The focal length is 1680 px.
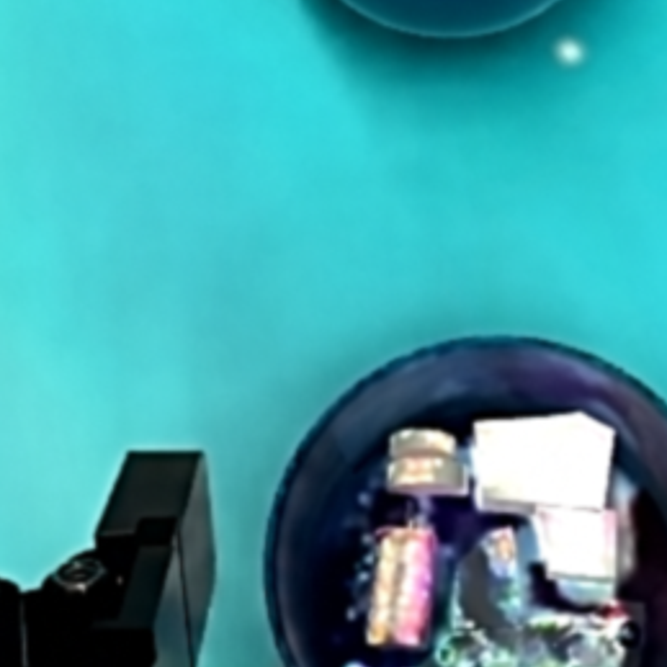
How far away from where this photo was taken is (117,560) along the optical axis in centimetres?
16.2

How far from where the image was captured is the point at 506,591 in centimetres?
23.3

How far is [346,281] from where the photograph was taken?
10.54 inches

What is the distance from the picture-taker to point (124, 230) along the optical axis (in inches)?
10.74

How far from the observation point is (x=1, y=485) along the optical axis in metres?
0.259

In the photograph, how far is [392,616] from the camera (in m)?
0.229

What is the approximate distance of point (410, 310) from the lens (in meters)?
0.266

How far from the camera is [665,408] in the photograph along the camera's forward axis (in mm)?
223

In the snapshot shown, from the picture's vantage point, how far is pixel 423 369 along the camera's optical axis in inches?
9.10

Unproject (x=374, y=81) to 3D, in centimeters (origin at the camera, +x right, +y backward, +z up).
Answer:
(0.7, -28.0, 4.2)

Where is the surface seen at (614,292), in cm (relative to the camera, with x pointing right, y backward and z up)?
(4.5, -26.5, 0.7)

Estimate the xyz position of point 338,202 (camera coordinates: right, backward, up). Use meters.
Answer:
(0.001, -0.273, 0.021)
